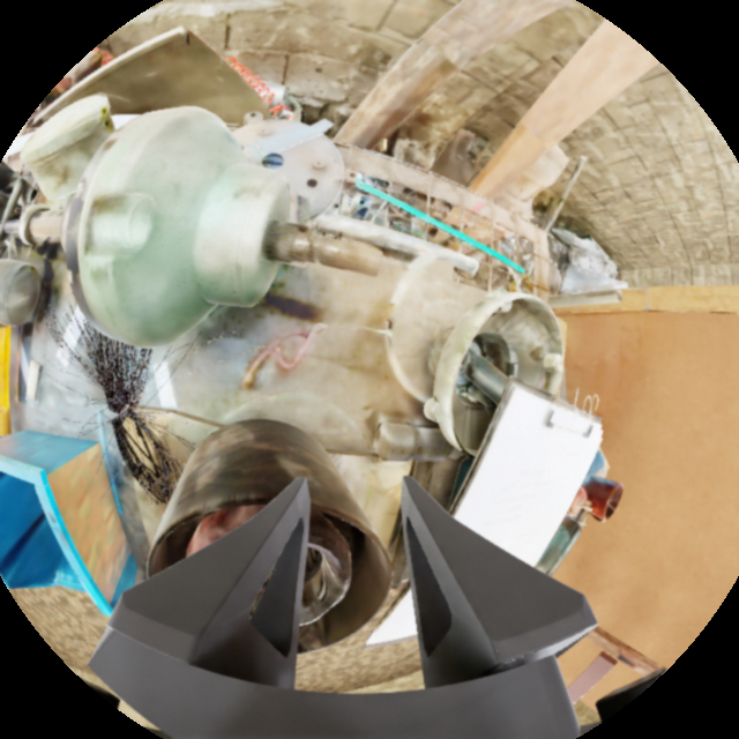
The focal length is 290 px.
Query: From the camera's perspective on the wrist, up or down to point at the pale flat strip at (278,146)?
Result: Up.
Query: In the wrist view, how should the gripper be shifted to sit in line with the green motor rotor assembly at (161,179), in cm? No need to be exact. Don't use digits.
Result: Nine centimetres left / thirteen centimetres up.
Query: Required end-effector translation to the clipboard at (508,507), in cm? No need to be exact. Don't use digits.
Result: Fourteen centimetres right / thirteen centimetres down / nine centimetres forward.
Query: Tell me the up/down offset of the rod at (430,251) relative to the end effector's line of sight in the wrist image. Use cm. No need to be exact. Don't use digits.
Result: Nine centimetres up.
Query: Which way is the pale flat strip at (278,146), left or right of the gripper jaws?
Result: Left.
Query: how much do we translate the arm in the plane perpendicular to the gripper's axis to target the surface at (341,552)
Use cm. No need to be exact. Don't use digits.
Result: One centimetre left / eight centimetres down.
